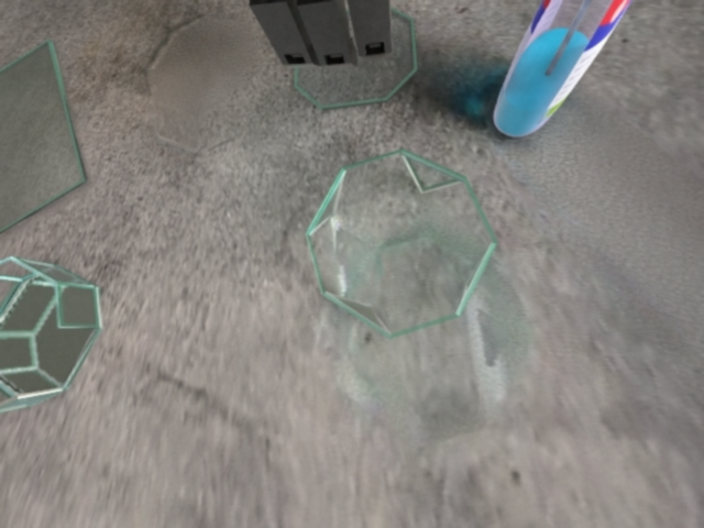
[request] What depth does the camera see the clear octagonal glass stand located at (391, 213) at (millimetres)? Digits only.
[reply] 238
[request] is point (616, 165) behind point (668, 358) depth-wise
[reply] yes
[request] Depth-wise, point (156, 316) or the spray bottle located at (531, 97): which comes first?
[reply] spray bottle located at (531, 97)
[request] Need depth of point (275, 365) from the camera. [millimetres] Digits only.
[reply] 262
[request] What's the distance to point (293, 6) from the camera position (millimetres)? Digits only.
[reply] 219
